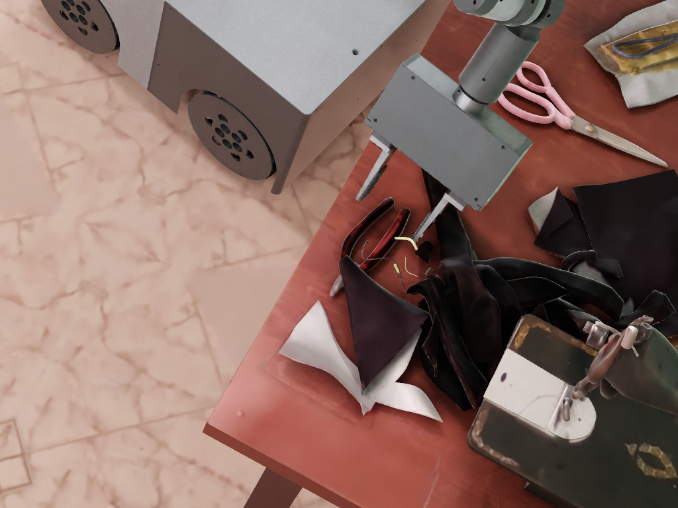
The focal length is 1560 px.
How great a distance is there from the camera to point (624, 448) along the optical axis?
162.8 centimetres

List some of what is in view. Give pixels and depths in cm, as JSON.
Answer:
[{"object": "dark scrap", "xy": [374, 318], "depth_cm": 167.2}, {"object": "pliers", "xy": [354, 237], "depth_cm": 172.9}, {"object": "pink handled scissors", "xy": [565, 122], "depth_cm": 185.6}]

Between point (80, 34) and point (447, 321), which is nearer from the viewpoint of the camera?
point (447, 321)

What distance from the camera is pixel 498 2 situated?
1.490 meters

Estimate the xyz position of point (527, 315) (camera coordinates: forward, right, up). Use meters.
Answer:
(1.672, 0.201, -0.065)

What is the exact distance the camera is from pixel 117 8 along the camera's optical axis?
249.7 centimetres

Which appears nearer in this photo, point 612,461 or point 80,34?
point 612,461

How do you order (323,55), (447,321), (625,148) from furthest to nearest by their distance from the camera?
(323,55), (625,148), (447,321)

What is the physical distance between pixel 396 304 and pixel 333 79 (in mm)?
779

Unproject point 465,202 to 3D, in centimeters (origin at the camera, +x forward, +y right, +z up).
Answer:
(165.5, 13.4, 5.4)

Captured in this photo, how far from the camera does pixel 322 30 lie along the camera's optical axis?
95.49 inches

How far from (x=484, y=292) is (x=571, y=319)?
111 millimetres

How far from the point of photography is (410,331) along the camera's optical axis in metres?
1.669

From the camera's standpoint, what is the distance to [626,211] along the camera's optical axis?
183.3 centimetres

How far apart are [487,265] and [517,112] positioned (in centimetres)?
22.5

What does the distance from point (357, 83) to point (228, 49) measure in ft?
0.770

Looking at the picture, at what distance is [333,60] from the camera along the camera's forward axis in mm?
2407

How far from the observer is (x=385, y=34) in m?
2.447
